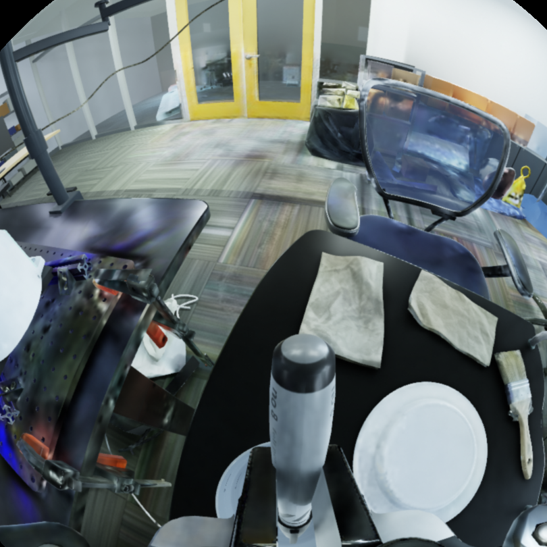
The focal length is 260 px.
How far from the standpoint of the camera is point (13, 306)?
0.601 ft

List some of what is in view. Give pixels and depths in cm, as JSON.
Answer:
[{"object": "paintbrush", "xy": [515, 396], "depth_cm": 21.8}, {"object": "beige rectangular sheet", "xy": [343, 292], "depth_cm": 35.4}, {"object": "marker", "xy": [302, 446], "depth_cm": 3.4}, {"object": "office chair", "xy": [421, 152], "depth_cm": 76.4}]

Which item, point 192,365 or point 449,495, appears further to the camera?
point 192,365

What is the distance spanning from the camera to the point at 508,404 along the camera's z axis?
0.719ft

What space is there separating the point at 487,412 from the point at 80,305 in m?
0.545

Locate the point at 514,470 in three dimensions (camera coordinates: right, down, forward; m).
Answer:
(0.326, 0.256, 0.160)

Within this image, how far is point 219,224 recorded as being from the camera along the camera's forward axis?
5.138ft

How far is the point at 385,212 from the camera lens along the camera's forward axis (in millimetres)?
1634

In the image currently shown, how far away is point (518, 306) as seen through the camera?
110.0cm

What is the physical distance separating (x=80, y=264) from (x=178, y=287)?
101.6 cm

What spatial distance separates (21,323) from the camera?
19.0 cm

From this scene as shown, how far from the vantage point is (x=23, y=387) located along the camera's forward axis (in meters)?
0.180

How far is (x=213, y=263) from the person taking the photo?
1357mm

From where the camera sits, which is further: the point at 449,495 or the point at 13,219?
the point at 13,219

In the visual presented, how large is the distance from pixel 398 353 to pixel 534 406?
0.273 m

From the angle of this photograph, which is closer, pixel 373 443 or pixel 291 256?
pixel 373 443

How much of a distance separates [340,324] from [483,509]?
329 mm

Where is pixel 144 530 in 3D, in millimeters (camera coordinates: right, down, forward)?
(-503, 935, 526)
